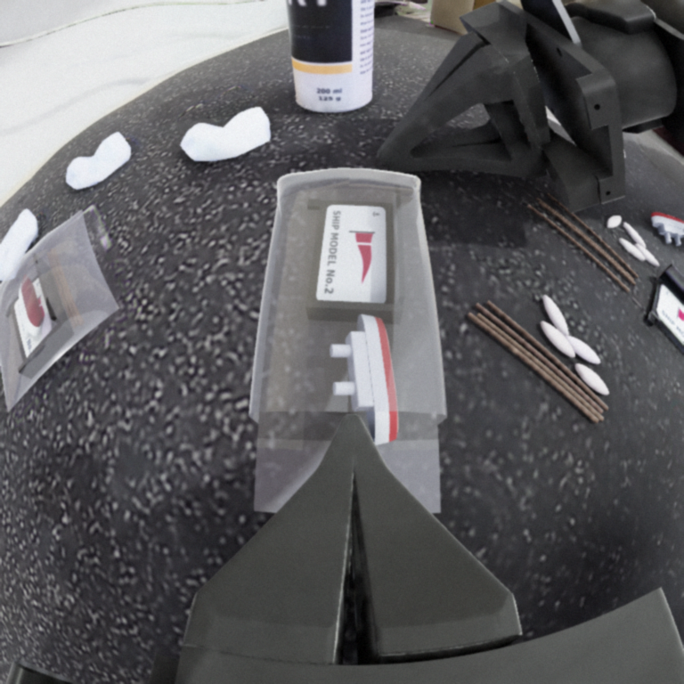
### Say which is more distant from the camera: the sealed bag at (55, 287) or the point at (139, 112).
The point at (139, 112).

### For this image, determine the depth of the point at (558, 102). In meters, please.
0.115m.

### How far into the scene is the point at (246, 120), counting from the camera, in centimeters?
17.3cm or so.

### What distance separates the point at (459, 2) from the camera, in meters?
0.249m from the camera.

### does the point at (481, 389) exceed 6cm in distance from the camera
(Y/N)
Y

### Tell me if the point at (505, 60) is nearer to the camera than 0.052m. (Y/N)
N

